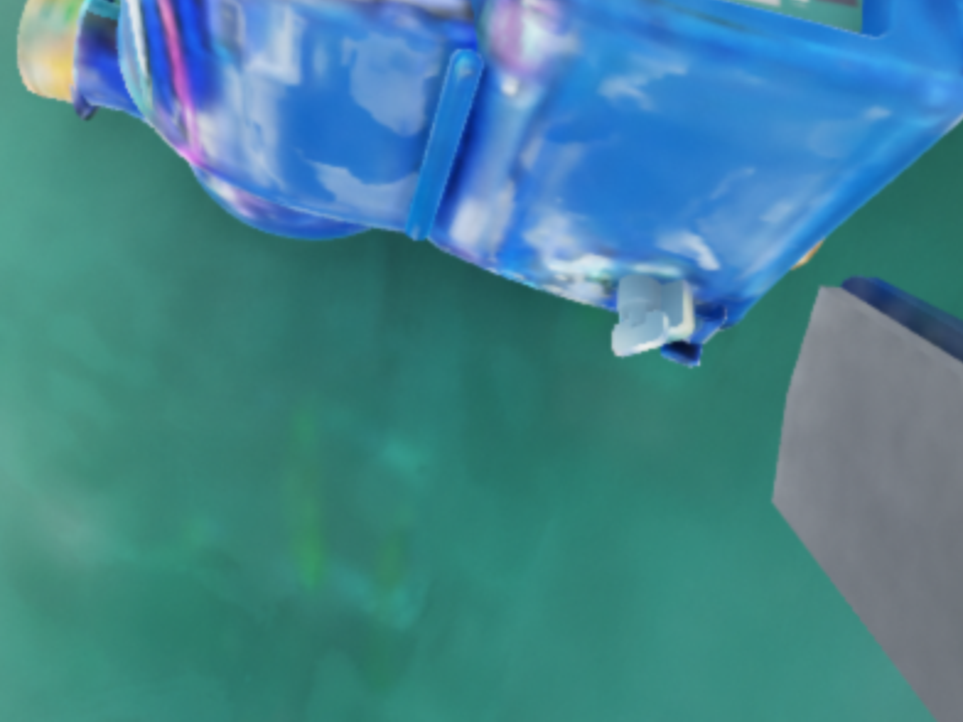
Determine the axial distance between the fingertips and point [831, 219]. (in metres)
0.058 m

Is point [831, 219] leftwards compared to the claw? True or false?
false

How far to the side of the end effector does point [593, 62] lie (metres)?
right by 0.029 m

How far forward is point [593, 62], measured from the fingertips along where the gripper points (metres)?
0.046 m

